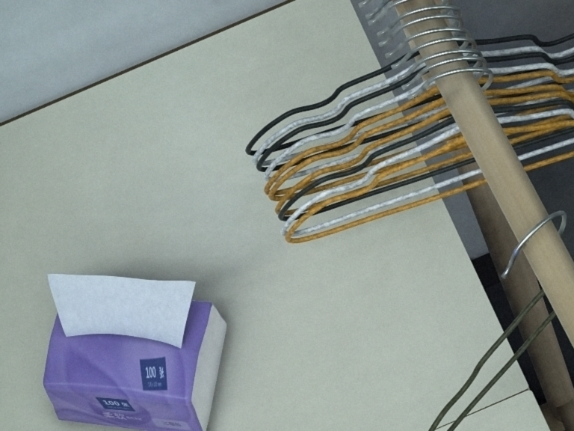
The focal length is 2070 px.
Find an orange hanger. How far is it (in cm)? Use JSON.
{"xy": [439, 150], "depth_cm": 140.9}
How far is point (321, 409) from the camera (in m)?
1.597
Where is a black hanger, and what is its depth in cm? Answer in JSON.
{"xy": [357, 168], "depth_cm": 145.4}
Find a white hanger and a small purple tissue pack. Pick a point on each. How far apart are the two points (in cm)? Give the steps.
White hanger: pixel (306, 206), depth ≈ 145.5 cm
Small purple tissue pack: pixel (116, 381), depth ≈ 156.7 cm
Offset in the image plane ≈ 19.7 cm
Depth offset = 156.7 - 145.5 = 11.2 cm
Straight-line distance = sqrt(offset in the image plane^2 + depth offset^2) = sqrt(19.7^2 + 11.2^2) = 22.7 cm
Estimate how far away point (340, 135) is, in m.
1.686
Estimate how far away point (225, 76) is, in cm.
172.3
